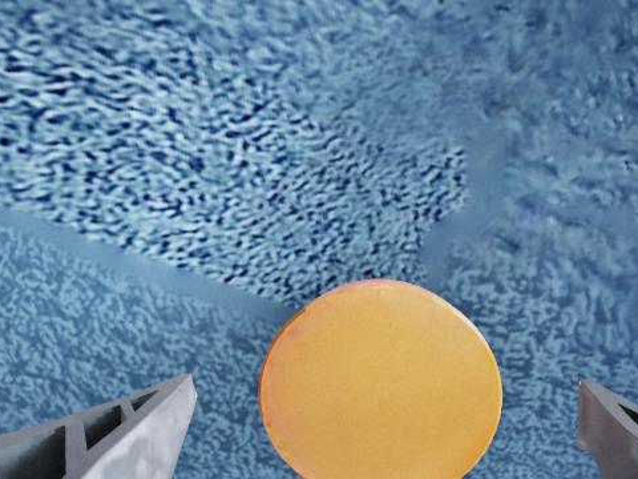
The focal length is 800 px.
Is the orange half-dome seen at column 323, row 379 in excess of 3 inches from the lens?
yes
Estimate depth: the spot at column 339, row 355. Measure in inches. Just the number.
5.1
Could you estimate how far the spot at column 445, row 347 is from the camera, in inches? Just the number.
5.0
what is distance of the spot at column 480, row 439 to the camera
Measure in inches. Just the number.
5.2
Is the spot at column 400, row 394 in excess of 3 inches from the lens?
yes
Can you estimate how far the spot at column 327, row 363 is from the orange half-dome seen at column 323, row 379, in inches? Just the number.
0.1
